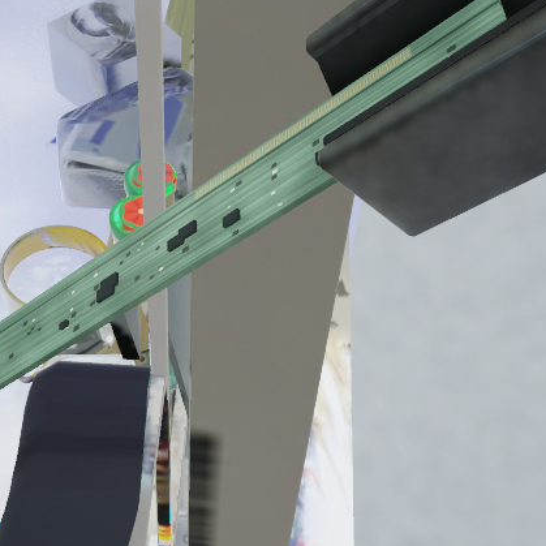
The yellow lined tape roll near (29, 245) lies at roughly 79.7 cm from the camera.
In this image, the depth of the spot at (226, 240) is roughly 19.4 cm.
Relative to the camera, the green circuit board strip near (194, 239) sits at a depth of 20.2 cm.
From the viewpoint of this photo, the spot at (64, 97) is 91.5 cm away.
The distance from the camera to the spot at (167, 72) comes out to 86.9 cm.
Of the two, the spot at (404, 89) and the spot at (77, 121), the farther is the spot at (77, 121).
